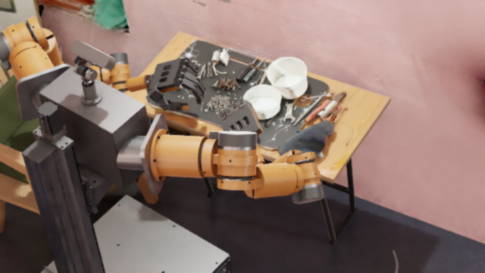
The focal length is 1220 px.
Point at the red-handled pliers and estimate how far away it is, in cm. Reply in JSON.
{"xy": [336, 111], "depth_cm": 457.3}
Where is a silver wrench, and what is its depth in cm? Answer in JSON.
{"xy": [289, 107], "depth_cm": 459.9}
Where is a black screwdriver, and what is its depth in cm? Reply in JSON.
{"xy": [242, 73], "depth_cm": 473.5}
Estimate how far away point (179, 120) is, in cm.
462.2
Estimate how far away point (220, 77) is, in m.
4.761
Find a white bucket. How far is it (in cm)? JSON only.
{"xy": [286, 78], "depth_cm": 470.8}
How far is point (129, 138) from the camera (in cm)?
392.0
